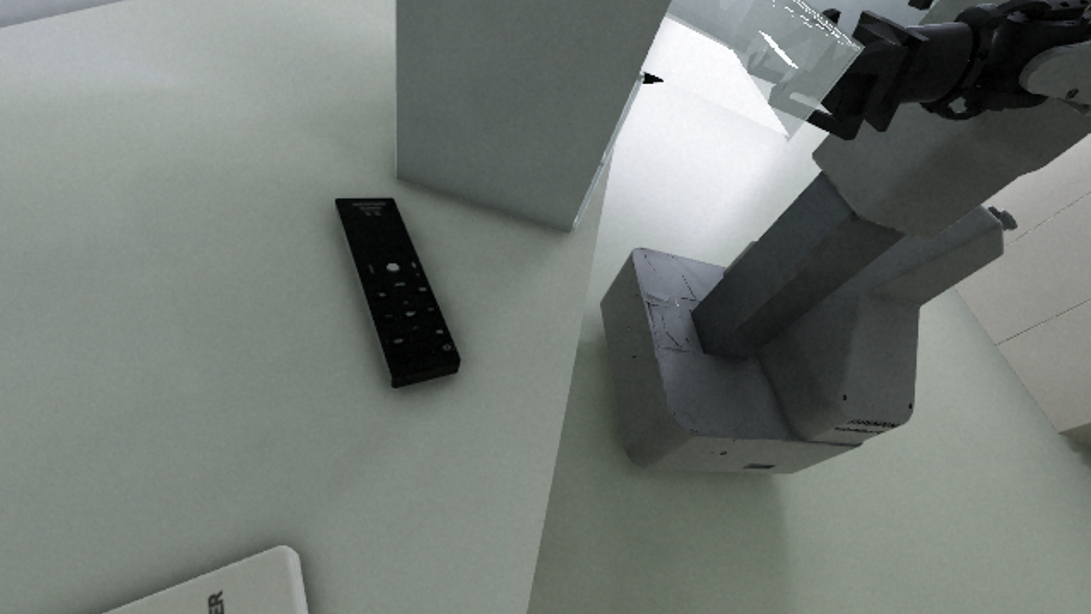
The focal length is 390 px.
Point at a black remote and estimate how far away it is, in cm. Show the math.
Position in the image: (402, 324)
Edges: (362, 296), (425, 276)
Span in the image = √((425 - 362)² + (296 - 276)²) = 66 px
Physical span ≈ 4.1 cm
Depth = focal length × physical span / span in the image = 390 × 4.1 / 66 = 24.2 cm
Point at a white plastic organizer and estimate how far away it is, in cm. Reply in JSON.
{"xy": [530, 52], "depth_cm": 25.7}
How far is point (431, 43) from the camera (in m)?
0.255
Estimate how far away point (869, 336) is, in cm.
73.6
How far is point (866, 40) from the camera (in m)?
0.322
